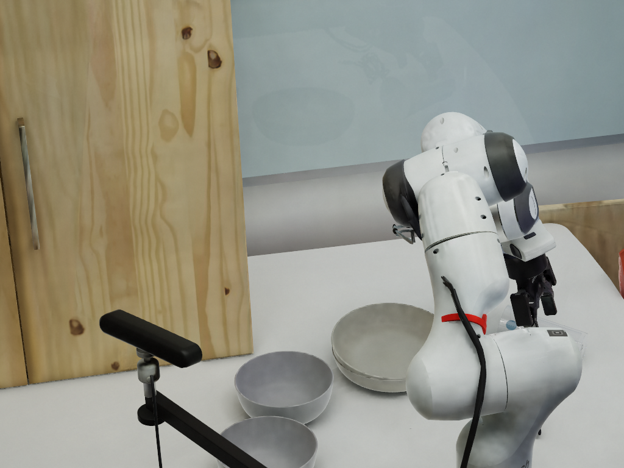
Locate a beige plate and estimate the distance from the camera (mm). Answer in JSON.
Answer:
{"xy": [381, 386], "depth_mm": 3874}

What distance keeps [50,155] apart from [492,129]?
3.133 feet

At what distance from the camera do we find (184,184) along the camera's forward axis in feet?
12.545

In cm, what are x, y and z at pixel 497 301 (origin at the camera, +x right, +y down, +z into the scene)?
(26.4, 9.6, 321.3)

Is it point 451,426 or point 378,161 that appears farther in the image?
point 378,161

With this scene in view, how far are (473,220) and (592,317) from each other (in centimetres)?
93.1

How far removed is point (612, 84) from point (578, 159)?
0.182 m

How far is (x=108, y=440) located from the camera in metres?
3.818

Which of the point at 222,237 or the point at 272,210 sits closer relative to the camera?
the point at 222,237

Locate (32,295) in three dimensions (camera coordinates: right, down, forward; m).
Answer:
(-0.479, 0.105, 3.876)

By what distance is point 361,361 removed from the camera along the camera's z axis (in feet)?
12.990

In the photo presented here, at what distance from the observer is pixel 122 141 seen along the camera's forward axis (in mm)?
3760

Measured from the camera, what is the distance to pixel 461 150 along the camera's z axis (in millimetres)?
3327

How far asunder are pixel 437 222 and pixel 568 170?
1.237 metres

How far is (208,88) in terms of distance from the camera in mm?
3740

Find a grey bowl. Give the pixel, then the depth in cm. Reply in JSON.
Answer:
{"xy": [273, 384], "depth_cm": 391.6}

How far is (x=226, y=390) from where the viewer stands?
3.930m

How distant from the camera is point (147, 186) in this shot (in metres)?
3.811

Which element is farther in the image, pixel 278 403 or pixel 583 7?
pixel 583 7
